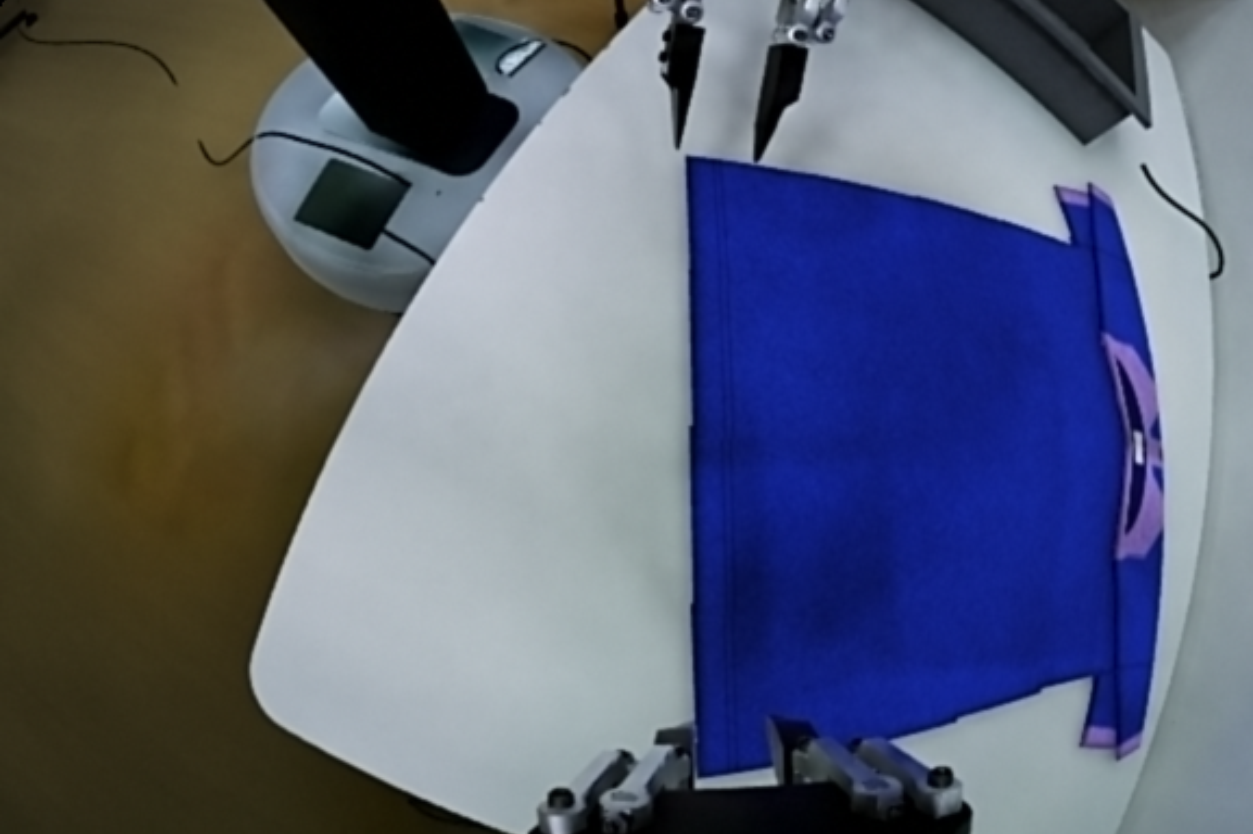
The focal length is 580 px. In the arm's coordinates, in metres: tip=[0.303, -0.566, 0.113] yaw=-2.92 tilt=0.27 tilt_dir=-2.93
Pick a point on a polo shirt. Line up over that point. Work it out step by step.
Polo shirt: pixel (891, 459)
Where the gripper would land: (702, 700)
Error right in the image ≈ 0.103 m
Error up in the image ≈ 0.113 m
Image right, in the arm's axes = (cos(yaw), sin(yaw)) = (cos(-2.92), sin(-2.92)) = (-0.976, -0.220)
Image up, in the arm's axes = (-sin(yaw), cos(yaw)) = (0.220, -0.976)
Move = error right × image right + error up × image up = 0.103 × (-0.976, -0.220) + 0.113 × (0.220, -0.976) = (-0.076, -0.133) m
Goal = tip + move = (0.303, -0.566) + (-0.076, -0.133) = (0.227, -0.699) m
Length of the move = √((-0.076)² + (-0.133)²) = 0.153 m
Lined up to begin with (within 0.02 m)? 0.153 ≥ 0.02, so no
